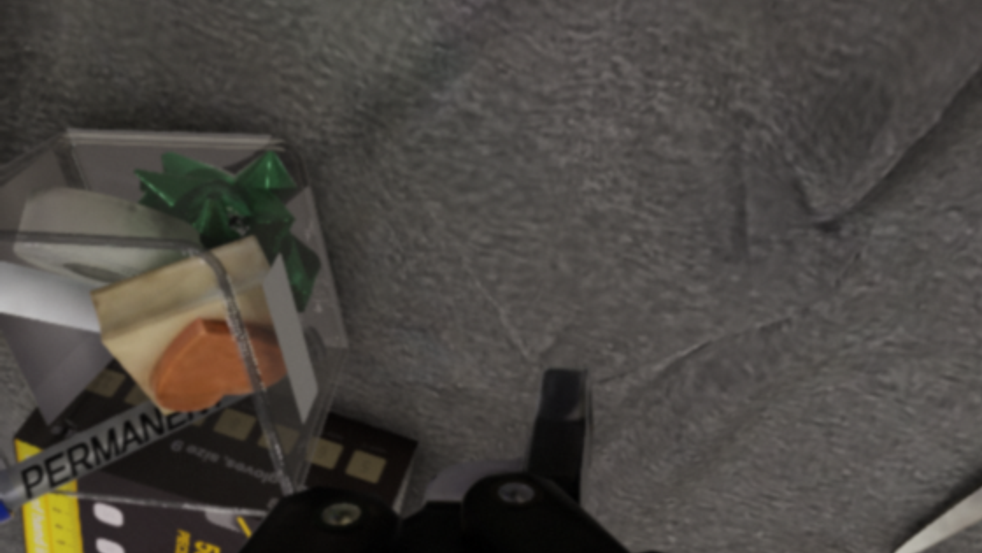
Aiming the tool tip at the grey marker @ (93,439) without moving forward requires 0.198 metres left and 0.081 metres down.
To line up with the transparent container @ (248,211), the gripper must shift left.
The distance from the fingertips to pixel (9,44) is 0.290 metres.
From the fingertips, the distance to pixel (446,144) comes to 0.193 metres.
